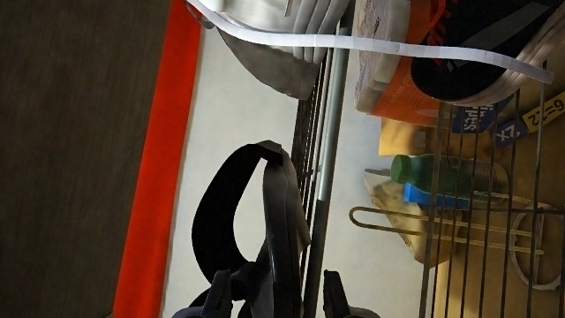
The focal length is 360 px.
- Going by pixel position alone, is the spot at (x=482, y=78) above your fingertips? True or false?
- True.
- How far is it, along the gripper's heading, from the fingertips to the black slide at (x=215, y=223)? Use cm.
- 15.7 cm.
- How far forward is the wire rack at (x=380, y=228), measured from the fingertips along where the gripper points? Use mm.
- 359 mm more.
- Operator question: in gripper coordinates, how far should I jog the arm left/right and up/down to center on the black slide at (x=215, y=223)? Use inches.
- Go 2.3 in left and 1.1 in down.
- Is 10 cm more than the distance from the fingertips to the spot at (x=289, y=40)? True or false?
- false
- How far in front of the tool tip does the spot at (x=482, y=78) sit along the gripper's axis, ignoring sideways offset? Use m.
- 0.184 m ahead.
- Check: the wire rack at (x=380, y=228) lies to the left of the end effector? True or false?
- false
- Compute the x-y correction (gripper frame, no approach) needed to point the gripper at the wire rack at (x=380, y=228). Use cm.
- You'd move 15.1 cm right and 11.4 cm down.
